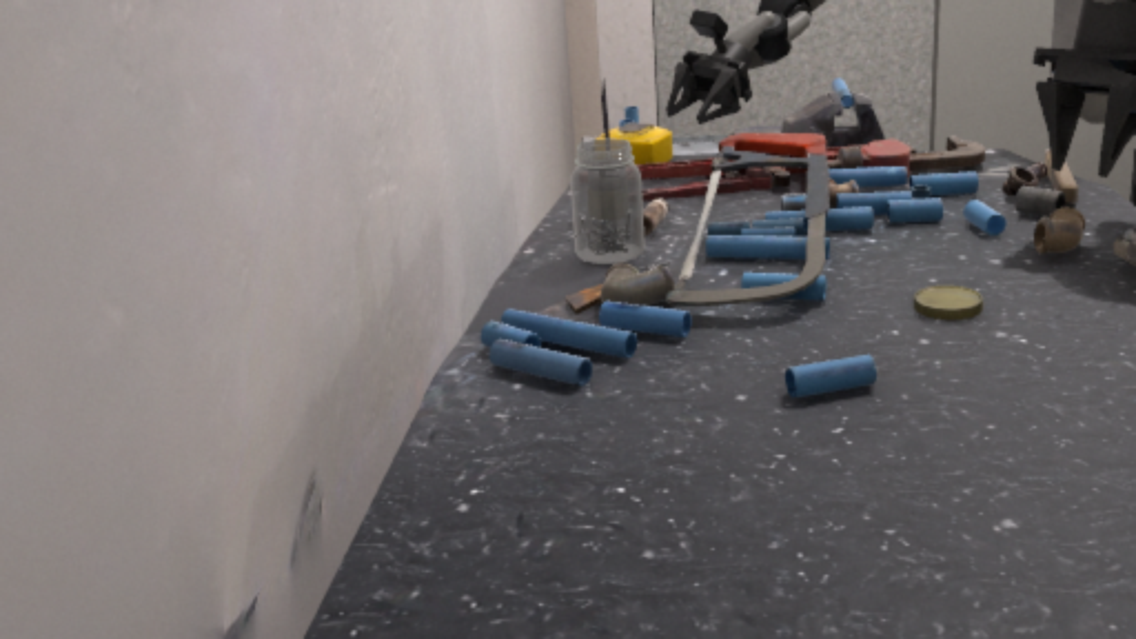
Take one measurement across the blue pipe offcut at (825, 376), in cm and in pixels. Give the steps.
Real size ≈ 6.3 cm
Endpoints: (785, 383), (876, 368)
Apparent size = sqrt((876 - 785)^2 + (383 - 368)^2) = 92 px
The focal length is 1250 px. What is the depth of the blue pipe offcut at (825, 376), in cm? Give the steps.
Depth = focal length * real size / apparent size = 1250 * 6.3 / 92 = 85.6 cm
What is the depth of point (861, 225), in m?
1.193
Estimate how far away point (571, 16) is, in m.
3.566
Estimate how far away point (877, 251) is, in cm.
114.1
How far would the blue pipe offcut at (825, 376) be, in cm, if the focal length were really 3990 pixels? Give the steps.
Depth = focal length * real size / apparent size = 3990 * 6.3 / 92 = 273.2 cm
